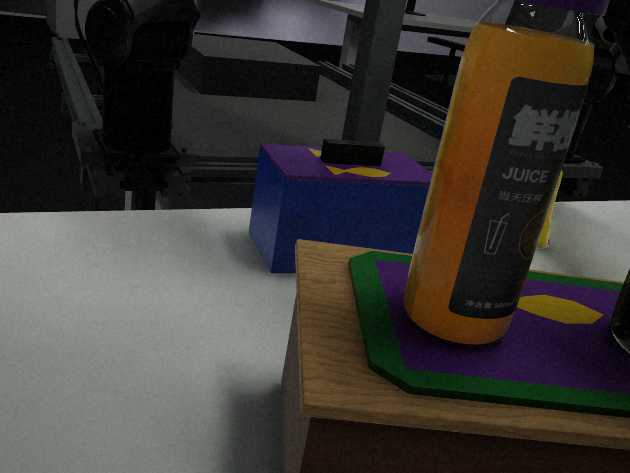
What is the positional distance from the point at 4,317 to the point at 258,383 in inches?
7.06

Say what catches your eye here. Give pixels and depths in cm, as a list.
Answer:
- orange juice bottle [523, 117]: 25.8 cm

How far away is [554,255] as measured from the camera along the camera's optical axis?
0.717 meters

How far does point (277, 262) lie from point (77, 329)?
0.179m

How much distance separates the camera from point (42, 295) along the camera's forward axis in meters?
0.478

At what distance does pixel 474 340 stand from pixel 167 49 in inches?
19.67

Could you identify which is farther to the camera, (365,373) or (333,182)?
(333,182)

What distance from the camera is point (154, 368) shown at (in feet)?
1.383

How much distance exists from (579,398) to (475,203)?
94mm

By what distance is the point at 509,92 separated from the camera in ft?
0.842

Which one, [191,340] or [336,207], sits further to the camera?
[336,207]

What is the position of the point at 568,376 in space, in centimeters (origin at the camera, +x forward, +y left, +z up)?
(29.4, -11.3, -6.2)

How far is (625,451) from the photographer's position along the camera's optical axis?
0.910 feet

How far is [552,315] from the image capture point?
34.7 centimetres

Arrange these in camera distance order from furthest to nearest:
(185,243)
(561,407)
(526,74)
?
(185,243)
(561,407)
(526,74)

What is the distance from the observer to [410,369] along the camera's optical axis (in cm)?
27.9

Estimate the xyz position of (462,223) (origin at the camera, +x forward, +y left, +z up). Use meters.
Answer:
(0.281, -0.063, 0.006)

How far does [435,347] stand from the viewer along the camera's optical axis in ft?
0.979
